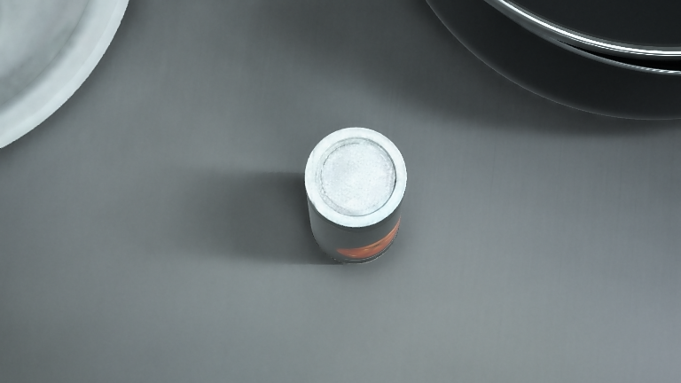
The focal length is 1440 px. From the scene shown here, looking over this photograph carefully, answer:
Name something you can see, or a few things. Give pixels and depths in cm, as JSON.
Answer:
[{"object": "small spice jar", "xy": [340, 246], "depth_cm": 61.4}]

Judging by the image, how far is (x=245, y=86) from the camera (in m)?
0.67

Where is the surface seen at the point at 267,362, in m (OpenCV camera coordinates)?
(-0.033, 0.076, 0.645)

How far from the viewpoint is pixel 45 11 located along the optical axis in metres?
0.68

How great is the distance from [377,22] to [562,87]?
10.9 centimetres

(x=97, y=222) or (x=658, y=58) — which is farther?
(x=97, y=222)

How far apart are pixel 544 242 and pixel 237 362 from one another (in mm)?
149

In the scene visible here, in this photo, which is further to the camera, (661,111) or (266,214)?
(266,214)

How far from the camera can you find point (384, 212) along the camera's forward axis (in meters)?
0.56

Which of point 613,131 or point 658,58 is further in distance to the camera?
point 613,131

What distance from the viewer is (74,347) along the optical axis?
64.6 centimetres

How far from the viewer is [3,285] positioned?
2.142 feet

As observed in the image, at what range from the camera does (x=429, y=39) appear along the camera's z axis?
2.218ft

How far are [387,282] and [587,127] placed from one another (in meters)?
0.12

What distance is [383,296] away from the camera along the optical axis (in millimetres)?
650

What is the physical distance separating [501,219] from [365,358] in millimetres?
89

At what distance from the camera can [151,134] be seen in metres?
0.67

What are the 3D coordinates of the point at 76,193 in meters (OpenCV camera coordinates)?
(-0.121, 0.001, 0.662)
